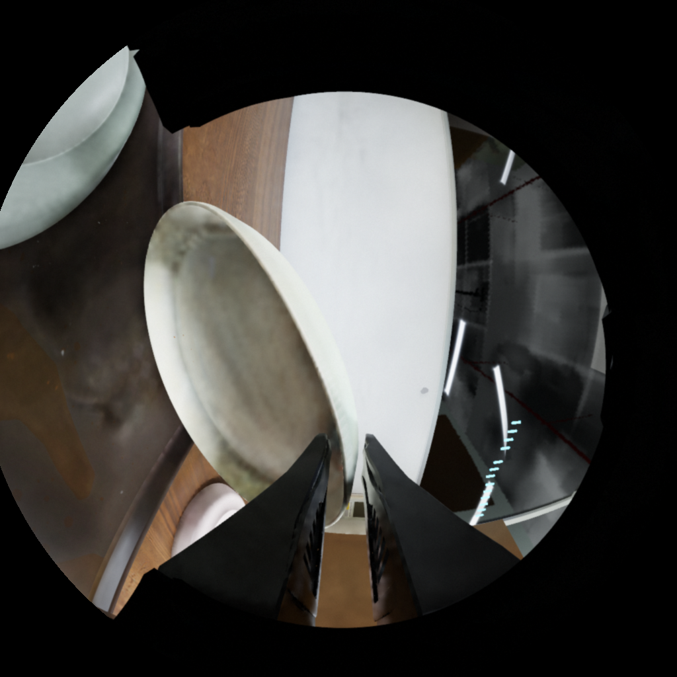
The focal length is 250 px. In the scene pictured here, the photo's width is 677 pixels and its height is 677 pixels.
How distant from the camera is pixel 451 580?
0.021 meters

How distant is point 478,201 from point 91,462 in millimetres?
740

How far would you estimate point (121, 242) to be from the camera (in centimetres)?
11.6

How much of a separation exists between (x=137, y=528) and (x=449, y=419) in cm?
66.2

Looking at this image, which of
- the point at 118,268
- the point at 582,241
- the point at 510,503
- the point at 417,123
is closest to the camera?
the point at 118,268

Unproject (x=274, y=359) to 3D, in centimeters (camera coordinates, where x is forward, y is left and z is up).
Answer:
(10.0, 2.6, -0.9)

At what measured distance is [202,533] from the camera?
17.2cm

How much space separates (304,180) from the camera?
454mm

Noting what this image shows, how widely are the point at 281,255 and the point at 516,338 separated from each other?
0.657 meters

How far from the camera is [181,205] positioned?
7.6 centimetres

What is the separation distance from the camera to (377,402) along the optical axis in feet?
1.803

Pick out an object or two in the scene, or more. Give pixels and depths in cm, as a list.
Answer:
- white plate (256, 418): 12.7 cm

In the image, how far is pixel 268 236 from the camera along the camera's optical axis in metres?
0.417

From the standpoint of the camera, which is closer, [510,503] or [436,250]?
[436,250]

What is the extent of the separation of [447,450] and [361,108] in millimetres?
910

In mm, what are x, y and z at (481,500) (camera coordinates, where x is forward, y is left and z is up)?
(654, -510, -576)

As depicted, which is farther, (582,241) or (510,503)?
(510,503)

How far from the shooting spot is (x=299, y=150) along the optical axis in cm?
43.7
